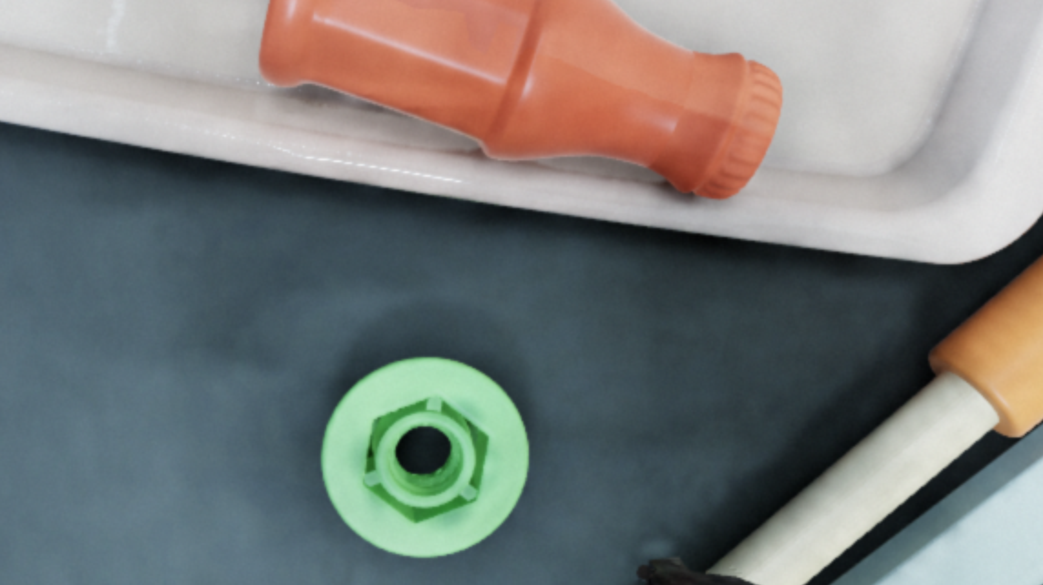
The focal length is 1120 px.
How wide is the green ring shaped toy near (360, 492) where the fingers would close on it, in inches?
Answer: 1.3 inches
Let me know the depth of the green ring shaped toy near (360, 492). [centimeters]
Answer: 18.5 centimeters
